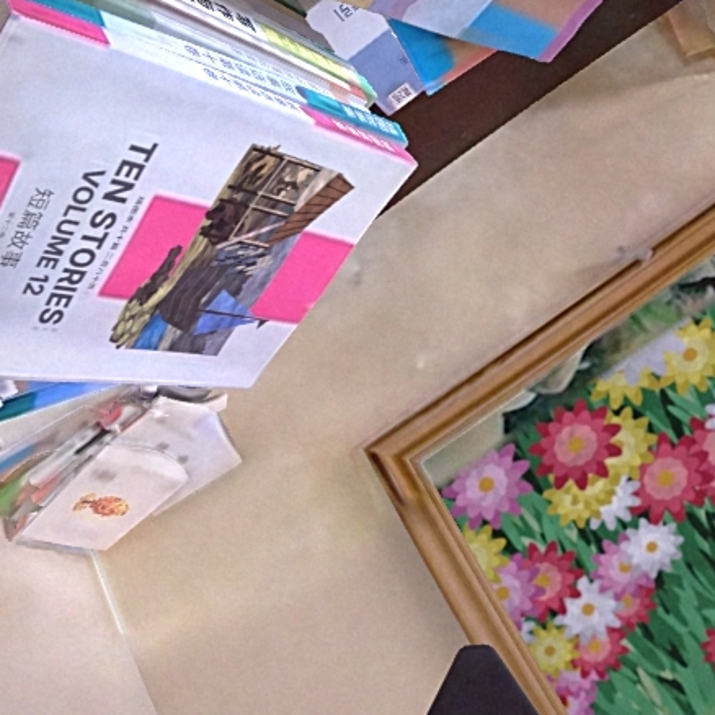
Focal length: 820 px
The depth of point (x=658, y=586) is 78 centimetres.
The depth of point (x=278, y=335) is 47 centimetres.
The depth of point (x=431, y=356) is 97 centimetres.
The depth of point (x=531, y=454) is 88 centimetres.
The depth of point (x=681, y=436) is 80 centimetres.
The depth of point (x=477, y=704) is 9 centimetres.
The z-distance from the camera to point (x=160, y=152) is 33 centimetres.
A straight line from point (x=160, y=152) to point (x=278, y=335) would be 16 centimetres long.
